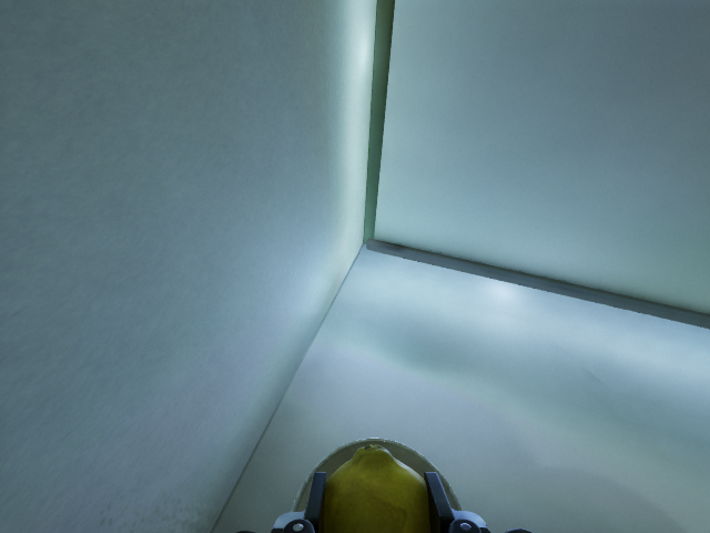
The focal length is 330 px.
Question: Tell me the distance between point (200,489) and point (12,354). (in m) Leave out the unit.
Answer: 0.167

Question: Let me check the distance from point (683,471) to point (617,243). (in m) Leave out the unit.
Answer: 0.202

Question: what depth is point (683,471) at
(in m) Leave out the unit.
Answer: 0.279

Question: More than 0.2 metres between the camera and point (617,243)? Yes or no?
Answer: Yes

Question: which of point (627,268) and point (12,354) does the camera see from farther away
Answer: point (627,268)

Question: Would you say point (200,489) is behind point (412,433), depth-wise, from the camera's view? Yes or no?
Answer: No

Question: What's the depth to point (334,372)? (in m) Leave out the unit.
Answer: 0.339

